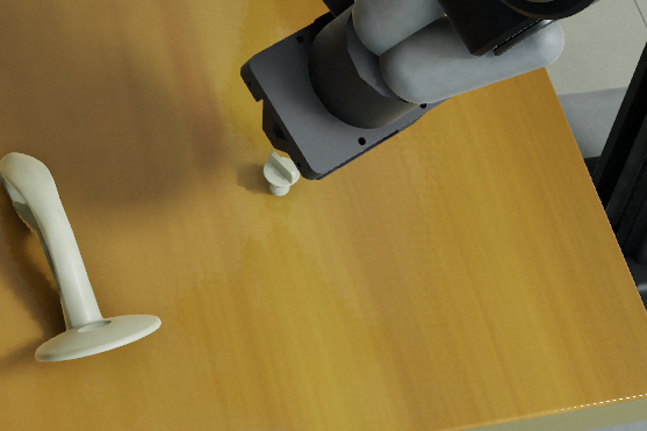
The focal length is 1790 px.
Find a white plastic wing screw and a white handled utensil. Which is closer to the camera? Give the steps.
White plastic wing screw: at (273, 172), depth ≈ 97.9 cm
White handled utensil: at (87, 333), depth ≈ 87.6 cm
Compare the depths: 87.6 < 97.9
Answer: white handled utensil
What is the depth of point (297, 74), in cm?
85.3
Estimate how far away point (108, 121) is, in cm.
100.3
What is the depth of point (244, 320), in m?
0.941
